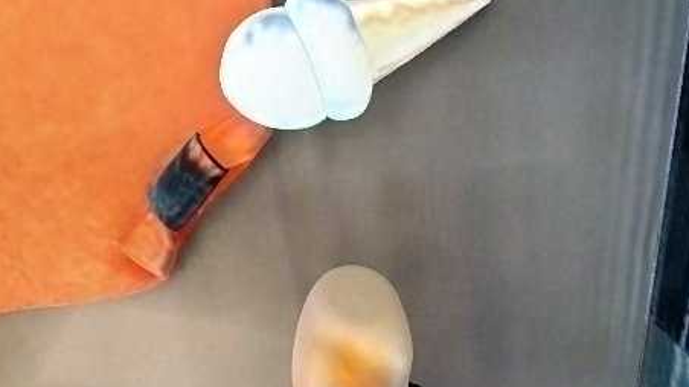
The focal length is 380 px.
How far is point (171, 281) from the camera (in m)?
0.166
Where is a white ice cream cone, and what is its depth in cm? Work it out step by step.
Pixel: (330, 60)
Edge pixels: (354, 117), (356, 0)
Apparent size = √((356 - 354)² + (117 - 0)²) = 117 px
Real size ≈ 3.5 cm
Depth = focal length · real size / apparent size = 380 · 3.5 / 117 = 11.4 cm
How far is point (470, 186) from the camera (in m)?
0.159
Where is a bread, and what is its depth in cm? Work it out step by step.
Pixel: (337, 364)
Edge pixels: (293, 379), (408, 379)
Apparent size = 408 - 293 = 115 px
Real size ≈ 3.1 cm
Depth = focal length · real size / apparent size = 380 · 3.1 / 115 = 10.2 cm
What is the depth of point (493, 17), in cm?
14.1
